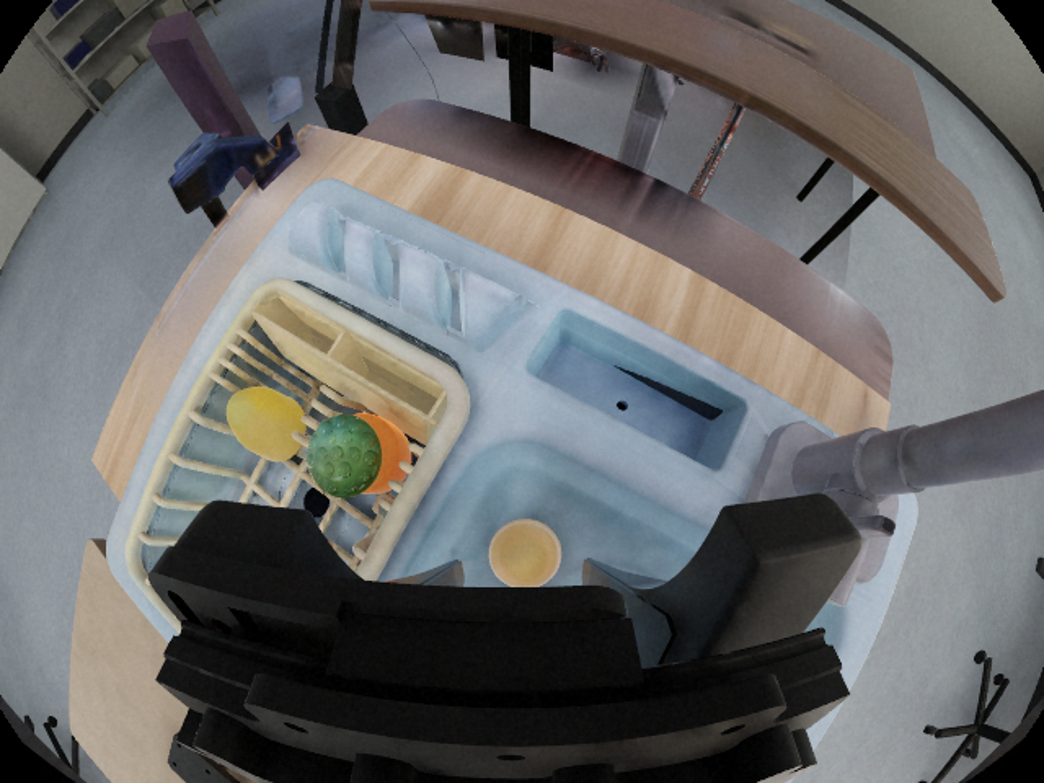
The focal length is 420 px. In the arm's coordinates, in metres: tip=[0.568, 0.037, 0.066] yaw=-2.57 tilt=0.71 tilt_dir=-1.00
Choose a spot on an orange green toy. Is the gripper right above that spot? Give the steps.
Orange green toy: pixel (343, 447)
Going straight down, the gripper lands at: (523, 562)
Error right in the picture ≈ -0.068 m
Error up in the picture ≈ 0.046 m
Picture right, in the arm's axes = (cos(yaw), sin(yaw)) = (cos(-2.57), sin(-2.57)) = (-0.841, -0.541)
Picture up, in the arm's axes = (-sin(yaw), cos(yaw)) = (0.541, -0.841)
Move = error right × picture right + error up × picture up = -0.068 × (-0.841, -0.541) + 0.046 × (0.541, -0.841) = (0.082, -0.002) m
Goal = tip + move = (0.568, 0.037) + (0.082, -0.002) = (0.650, 0.035) m
Distance to move = √(0.082² + (-0.002)²) = 0.082 m
Lined up (within 0.02 m)? 0.082 ≥ 0.02, so no
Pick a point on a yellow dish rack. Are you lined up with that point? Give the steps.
Yellow dish rack: pixel (416, 395)
Going straight down, the gripper lands at: (523, 562)
Error right in the picture ≈ -0.051 m
Error up in the picture ≈ 0.077 m
Picture right, in the arm's axes = (cos(yaw), sin(yaw)) = (cos(-2.57), sin(-2.57)) = (-0.841, -0.541)
Picture up, in the arm's axes = (-sin(yaw), cos(yaw)) = (0.541, -0.841)
Move = error right × picture right + error up × picture up = -0.051 × (-0.841, -0.541) + 0.077 × (0.541, -0.841) = (0.085, -0.037) m
Goal = tip + move = (0.568, 0.037) + (0.085, -0.037) = (0.653, 0.000) m
Distance to move = √(0.085² + (-0.037)²) = 0.093 m
Lined up (within 0.02 m)? 0.093 ≥ 0.02, so no
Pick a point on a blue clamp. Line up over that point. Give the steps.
Blue clamp: pixel (201, 190)
Going straight down, the gripper lands at: (523, 562)
Error right in the picture ≈ -0.260 m
Error up in the picture ≈ 0.253 m
Picture right, in the arm's axes = (cos(yaw), sin(yaw)) = (cos(-2.57), sin(-2.57)) = (-0.841, -0.541)
Picture up, in the arm's axes = (-sin(yaw), cos(yaw)) = (0.541, -0.841)
Move = error right × picture right + error up × picture up = -0.260 × (-0.841, -0.541) + 0.253 × (0.541, -0.841) = (0.356, -0.072) m
Goal = tip + move = (0.568, 0.037) + (0.356, -0.072) = (0.924, -0.035) m
Distance to move = √(0.356² + (-0.072)²) = 0.363 m
Lined up already (within 0.02 m)? 0.363 ≥ 0.02, so no
